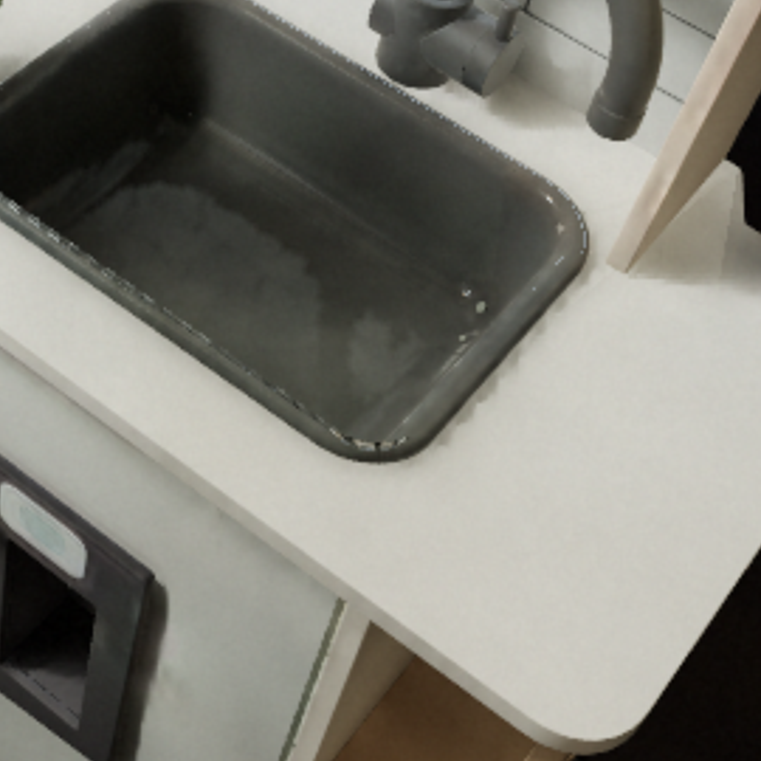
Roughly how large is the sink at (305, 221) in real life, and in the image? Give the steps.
Real span: about 24.1 cm
Edges: (55, 45), (504, 362)
Span in pixels = sqrt((504 - 55)^2 + (362 - 45)^2) = 550 px
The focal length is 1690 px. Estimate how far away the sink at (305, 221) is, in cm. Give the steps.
Distance = focal length * real span / span in pixels = 1690 * 24.1 / 550 = 74.1 cm
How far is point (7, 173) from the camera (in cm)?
73.9
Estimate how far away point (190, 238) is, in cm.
76.5
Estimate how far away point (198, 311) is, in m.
0.737
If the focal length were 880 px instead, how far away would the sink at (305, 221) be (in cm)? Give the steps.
Distance = focal length * real span / span in pixels = 880 * 24.1 / 550 = 38.6 cm
